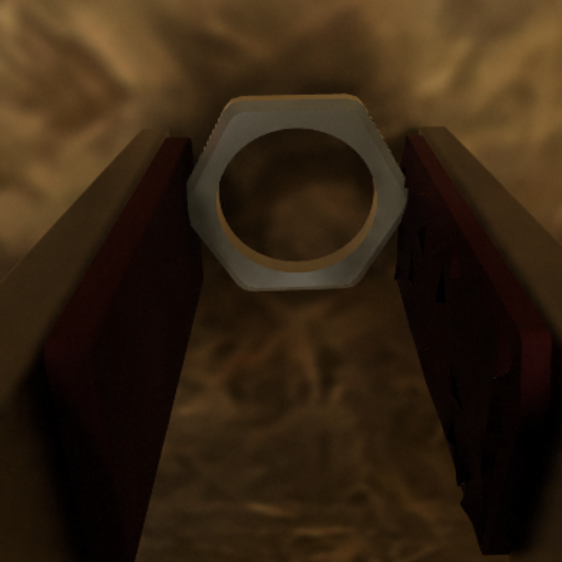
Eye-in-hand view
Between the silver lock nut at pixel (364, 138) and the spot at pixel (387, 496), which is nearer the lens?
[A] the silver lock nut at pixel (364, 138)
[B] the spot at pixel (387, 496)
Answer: A
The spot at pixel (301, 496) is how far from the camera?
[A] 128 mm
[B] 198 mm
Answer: A
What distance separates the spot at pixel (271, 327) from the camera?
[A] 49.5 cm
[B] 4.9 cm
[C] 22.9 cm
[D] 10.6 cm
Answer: D
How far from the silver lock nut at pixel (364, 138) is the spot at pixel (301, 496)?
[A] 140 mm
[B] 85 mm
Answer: B
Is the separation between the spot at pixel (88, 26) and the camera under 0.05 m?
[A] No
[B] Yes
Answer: A
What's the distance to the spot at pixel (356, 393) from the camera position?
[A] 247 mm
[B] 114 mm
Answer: B
